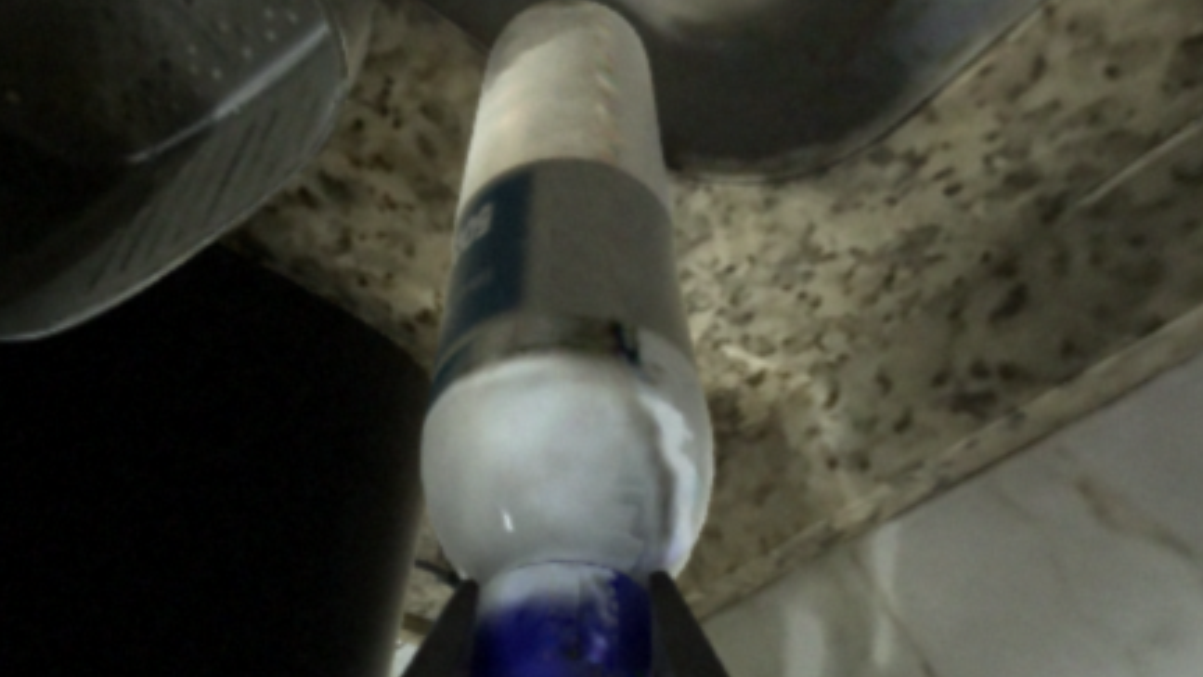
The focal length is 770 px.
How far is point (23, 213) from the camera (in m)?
0.294
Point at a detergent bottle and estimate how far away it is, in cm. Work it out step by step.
Pixel: (549, 185)
Edges: (446, 295), (681, 295)
Apparent size = 681 - 446 = 235 px
Real size: about 4.9 cm
Depth = focal length * real size / apparent size = 770 * 4.9 / 235 = 16.1 cm
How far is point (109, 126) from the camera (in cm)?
31.5
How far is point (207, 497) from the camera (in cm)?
27.1
